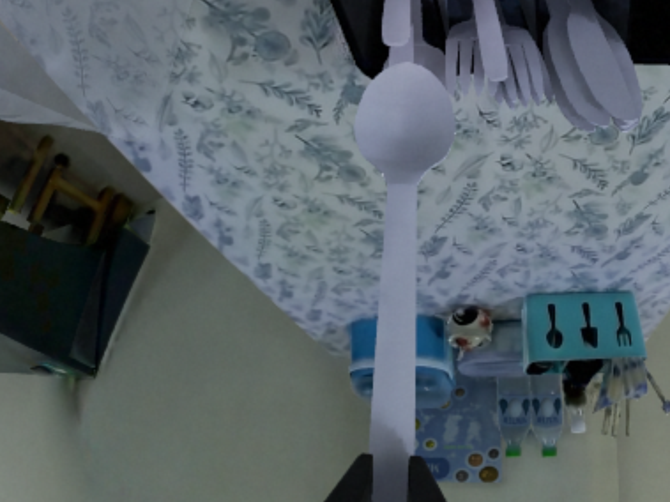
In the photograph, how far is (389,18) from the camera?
178 mm

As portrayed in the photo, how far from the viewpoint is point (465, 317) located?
72.5 centimetres

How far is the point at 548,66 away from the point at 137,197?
1925 mm

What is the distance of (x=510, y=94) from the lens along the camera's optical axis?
187mm

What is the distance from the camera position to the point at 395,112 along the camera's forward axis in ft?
0.51

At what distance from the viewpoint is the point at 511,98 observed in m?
0.19

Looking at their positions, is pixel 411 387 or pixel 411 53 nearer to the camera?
pixel 411 387

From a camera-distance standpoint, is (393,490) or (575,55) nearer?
(393,490)

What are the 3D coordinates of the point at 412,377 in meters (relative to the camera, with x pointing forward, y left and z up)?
(0.110, -0.019, -0.031)

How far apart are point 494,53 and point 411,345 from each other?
13.9 cm

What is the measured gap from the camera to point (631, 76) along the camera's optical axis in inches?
6.78

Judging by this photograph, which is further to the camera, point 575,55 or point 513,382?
point 513,382

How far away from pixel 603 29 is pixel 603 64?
0.03 metres

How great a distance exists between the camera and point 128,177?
175.1cm

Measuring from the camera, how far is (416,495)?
0.08 meters

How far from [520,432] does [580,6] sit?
76.2 cm

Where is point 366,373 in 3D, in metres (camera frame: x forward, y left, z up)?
(0.792, -0.054, -0.215)
